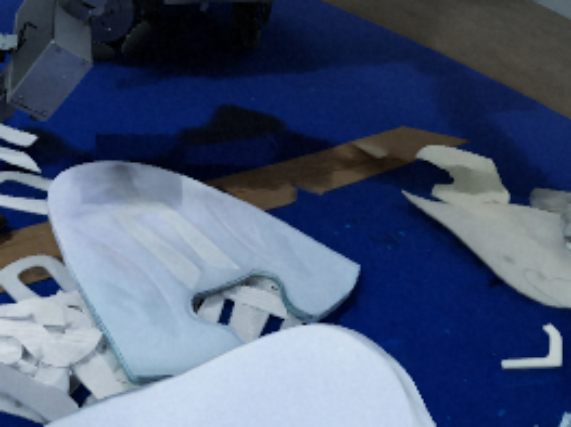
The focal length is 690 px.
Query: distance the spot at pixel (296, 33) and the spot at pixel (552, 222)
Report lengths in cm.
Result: 60.9 cm
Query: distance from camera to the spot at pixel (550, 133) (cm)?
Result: 119.6 cm
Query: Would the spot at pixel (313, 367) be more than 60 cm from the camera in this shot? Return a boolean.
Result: false
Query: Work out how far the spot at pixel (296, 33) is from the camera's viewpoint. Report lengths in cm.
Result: 127.3 cm
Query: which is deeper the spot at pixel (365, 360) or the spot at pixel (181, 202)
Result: the spot at pixel (181, 202)
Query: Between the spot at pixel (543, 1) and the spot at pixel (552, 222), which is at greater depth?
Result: the spot at pixel (543, 1)
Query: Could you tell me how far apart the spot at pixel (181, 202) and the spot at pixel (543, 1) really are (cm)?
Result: 180.5 cm
